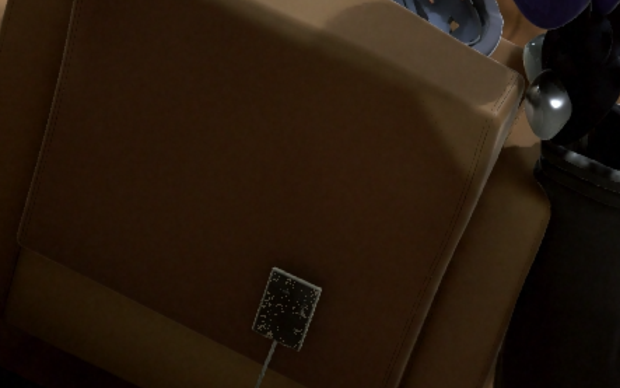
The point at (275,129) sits 3.81 m from the camera.
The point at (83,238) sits 4.05 m from the camera.
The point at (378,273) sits 3.88 m from the camera.
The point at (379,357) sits 3.97 m from the camera.
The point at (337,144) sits 3.78 m from the camera.
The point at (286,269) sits 3.94 m from the camera.
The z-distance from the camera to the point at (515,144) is 3.87 m.
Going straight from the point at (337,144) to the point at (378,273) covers 0.20 m.
